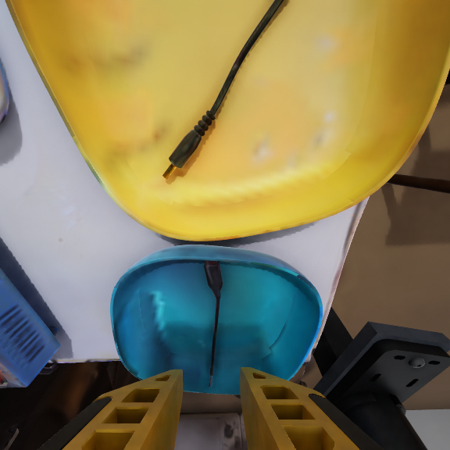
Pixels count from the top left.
### Is the gripper going to be short of the cable seen at (216, 279) even after moving 3 cm in the direction it points?
Options: No | Yes
Yes

### Checking alignment with the point at (5, 356): does the arm go left or right?
Options: right | left
left

### I'm the arm. In my wrist camera, how far is the barrel plug cable seen at (200, 131) above or below where I'm pointing?
Options: 12.5 cm down | 12.5 cm up
12.5 cm up

### To get my fingers lined up with the barrel plug cable seen at (200, 131), which way and how far do I move sideways?
0.6 cm left

### My hand camera: how far up or down to the cable seen at (216, 279) from my aim?
Options: 3.8 cm up | 3.8 cm down
3.8 cm up

